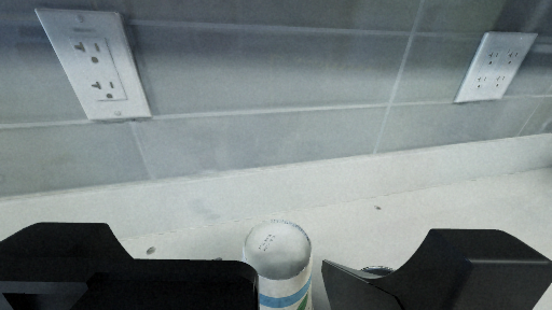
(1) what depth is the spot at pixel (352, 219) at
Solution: About 15.2 inches.
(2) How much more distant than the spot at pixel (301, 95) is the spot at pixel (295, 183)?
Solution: About 2.9 inches.
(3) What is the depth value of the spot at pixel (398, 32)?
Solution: About 11.3 inches.
